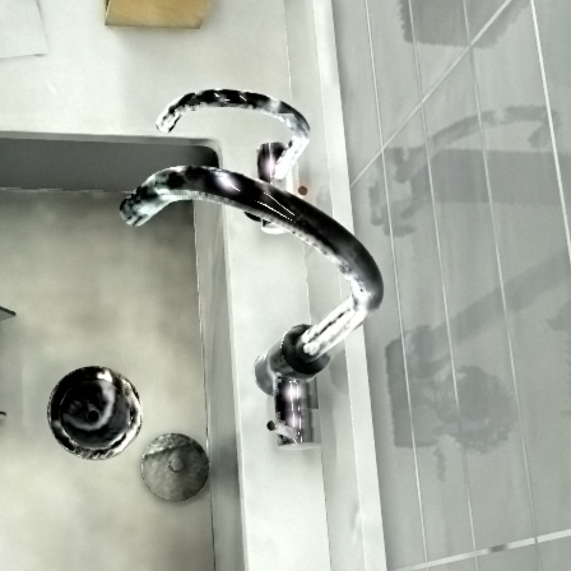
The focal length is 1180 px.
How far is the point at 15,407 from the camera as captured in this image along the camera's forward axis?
1.370 metres

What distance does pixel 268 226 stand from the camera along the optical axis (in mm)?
1269

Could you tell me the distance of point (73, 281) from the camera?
4.713 feet

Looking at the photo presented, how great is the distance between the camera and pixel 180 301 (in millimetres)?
1466

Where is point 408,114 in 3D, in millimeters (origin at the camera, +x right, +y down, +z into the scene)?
(114, -160, 1119)

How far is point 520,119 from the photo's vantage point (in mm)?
910

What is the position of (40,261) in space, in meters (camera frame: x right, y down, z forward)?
(-0.303, -0.029, 1.432)

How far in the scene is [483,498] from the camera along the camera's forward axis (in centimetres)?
95.6

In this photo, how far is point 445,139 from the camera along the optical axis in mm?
1039

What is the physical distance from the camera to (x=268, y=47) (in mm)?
1420

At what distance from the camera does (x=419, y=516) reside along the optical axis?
107.6 cm

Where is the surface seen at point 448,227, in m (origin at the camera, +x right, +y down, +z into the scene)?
(0.139, -0.050, 1.031)
